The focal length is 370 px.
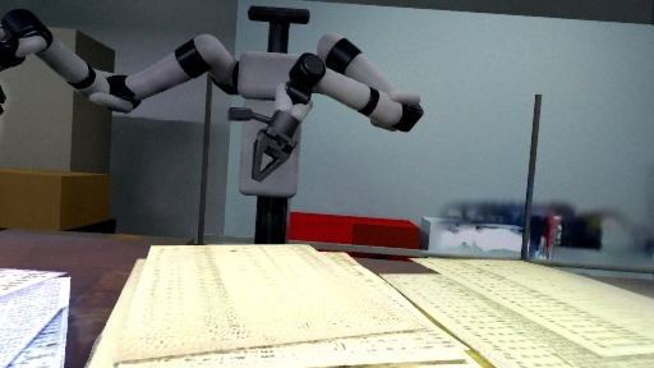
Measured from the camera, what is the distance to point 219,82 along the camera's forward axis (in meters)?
1.103

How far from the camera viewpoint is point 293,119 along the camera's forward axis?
743 mm

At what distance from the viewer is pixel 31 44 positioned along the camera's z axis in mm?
708

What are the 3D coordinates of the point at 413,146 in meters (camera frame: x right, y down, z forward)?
(0.495, -0.216, 2.130)

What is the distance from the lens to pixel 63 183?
1888 millimetres

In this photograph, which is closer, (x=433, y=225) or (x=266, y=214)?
(x=266, y=214)

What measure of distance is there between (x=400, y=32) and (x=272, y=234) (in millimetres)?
1481

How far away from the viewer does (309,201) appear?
214.9 cm

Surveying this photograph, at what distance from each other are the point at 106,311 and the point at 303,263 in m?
0.193

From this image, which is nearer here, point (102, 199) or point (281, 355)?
point (281, 355)

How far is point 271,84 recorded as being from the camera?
103.7 centimetres

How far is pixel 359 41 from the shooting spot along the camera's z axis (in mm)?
2109

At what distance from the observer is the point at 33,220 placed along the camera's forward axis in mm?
1883

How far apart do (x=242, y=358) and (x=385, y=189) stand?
1974 mm

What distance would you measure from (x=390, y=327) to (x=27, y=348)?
0.715ft

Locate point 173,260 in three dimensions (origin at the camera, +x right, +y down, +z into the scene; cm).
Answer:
(-16.0, 7.9, 38.6)

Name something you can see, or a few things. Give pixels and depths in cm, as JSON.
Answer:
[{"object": "cream form sheet", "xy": [276, 303], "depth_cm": 28.6}, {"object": "white printed sheet", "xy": [22, 279], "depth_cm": 31.3}]

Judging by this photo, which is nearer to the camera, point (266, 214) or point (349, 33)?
point (266, 214)
